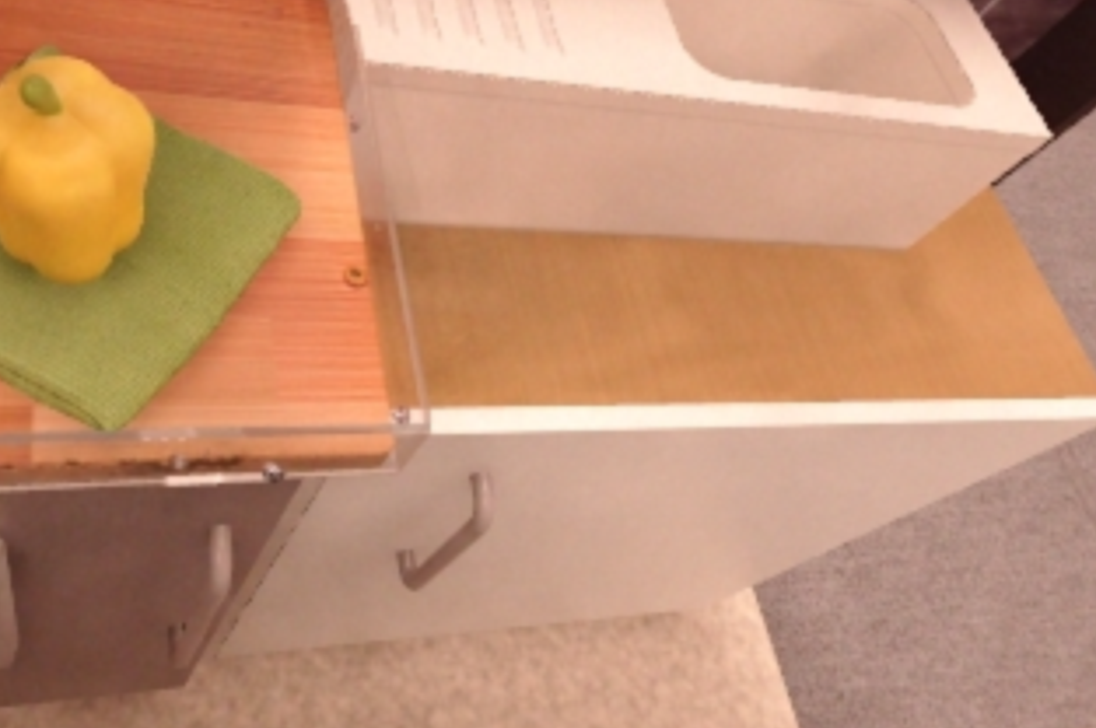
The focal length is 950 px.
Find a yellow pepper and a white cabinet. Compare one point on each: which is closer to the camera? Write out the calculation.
Yellow pepper: at (82, 141), depth ≈ 24.8 cm
White cabinet: at (614, 477), depth ≈ 48.5 cm
Compare the depths: 24.8 < 48.5
Closer: yellow pepper
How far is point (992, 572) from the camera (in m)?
1.03
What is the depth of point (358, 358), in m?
0.31
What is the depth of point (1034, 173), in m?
1.47
